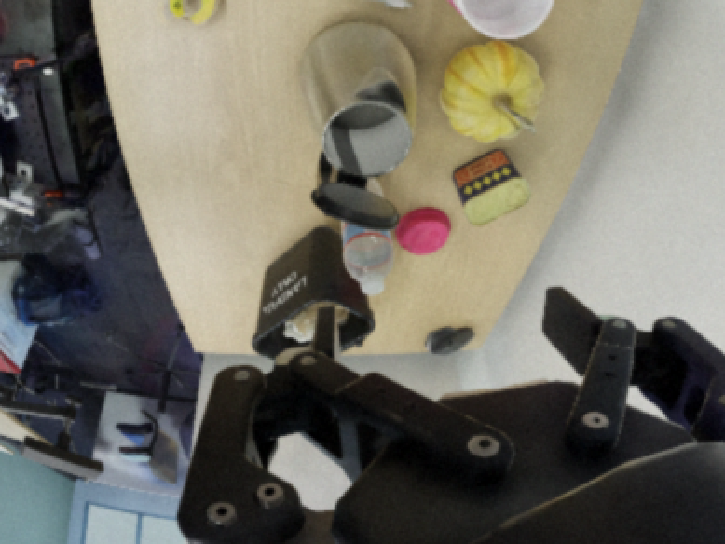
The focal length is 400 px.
Can you tell how far the small yellow tape roll at pixel (179, 4) is from the camera? Give it in inches. Round it. Number only. Answer: 14
Could you check if the white cable at pixel (388, 2) is closer to the camera than 9 inches? Reply YES or NO. Answer: NO.
From where this photo was taken, how far away is the yellow pumpkin at pixel (483, 82)? Give it in inches. Round it. Number only. Answer: 17
What's the distance from my viewpoint to the point at (718, 379)? Give it in inches. Round it. Number only. Answer: 3
